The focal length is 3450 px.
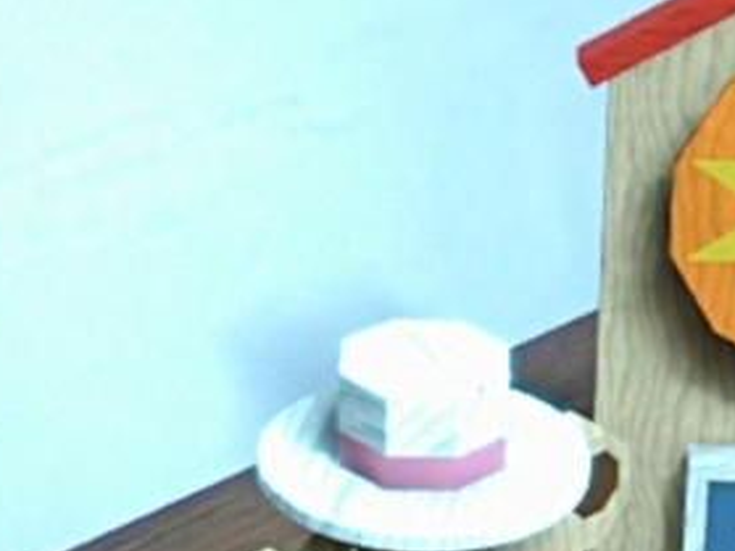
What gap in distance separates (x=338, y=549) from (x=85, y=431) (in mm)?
504

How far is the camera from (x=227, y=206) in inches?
49.14

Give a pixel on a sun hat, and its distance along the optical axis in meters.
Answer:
(438, 478), 0.732 meters

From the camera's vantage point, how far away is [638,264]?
1.09m

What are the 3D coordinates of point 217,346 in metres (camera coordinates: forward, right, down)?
(1.268, -0.055, 0.026)

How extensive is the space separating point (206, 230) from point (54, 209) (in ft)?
0.25

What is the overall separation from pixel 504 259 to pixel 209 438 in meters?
0.16

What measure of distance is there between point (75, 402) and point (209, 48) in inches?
5.29

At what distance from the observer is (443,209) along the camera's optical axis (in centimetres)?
133.6

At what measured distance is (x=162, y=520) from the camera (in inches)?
49.82

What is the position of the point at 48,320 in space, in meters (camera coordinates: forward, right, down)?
(1.201, -0.111, 0.016)

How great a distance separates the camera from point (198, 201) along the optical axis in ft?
4.06

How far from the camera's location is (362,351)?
0.74m

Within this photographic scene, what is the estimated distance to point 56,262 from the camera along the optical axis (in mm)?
1195

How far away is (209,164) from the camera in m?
1.23
